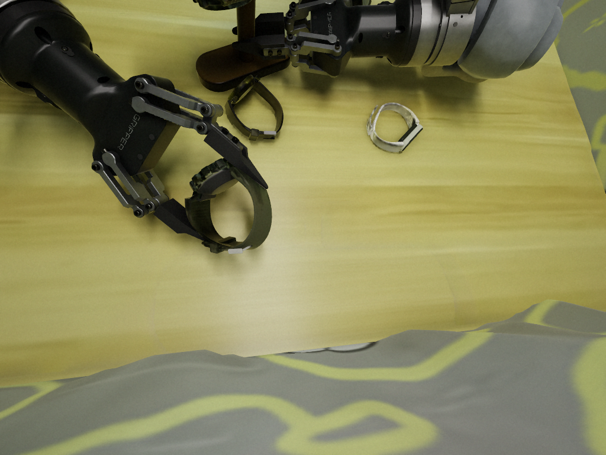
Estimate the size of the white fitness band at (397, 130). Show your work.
Real size ≈ 6.5 cm
Opposite edges: (374, 109), (410, 143)
Size in the image = √((410 - 374)² + (143 - 109)²) = 50 px
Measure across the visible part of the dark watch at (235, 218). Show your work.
Real size ≈ 7.5 cm
Opposite edges: (206, 166), (252, 249)
Size in the image = √((252 - 206)² + (249 - 166)²) = 95 px
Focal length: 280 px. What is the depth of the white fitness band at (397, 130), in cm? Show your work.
Depth = focal length · real size / size in the image = 280 · 6.5 / 50 = 36.4 cm
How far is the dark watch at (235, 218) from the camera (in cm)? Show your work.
Depth = focal length · real size / size in the image = 280 · 7.5 / 95 = 22.1 cm
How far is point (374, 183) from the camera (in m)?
0.353
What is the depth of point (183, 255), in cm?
29.0
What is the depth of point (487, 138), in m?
0.406
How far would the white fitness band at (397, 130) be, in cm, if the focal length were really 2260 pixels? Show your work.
Depth = focal length · real size / size in the image = 2260 · 6.5 / 50 = 293.8 cm
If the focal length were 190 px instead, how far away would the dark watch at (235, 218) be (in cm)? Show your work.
Depth = focal length · real size / size in the image = 190 · 7.5 / 95 = 15.0 cm
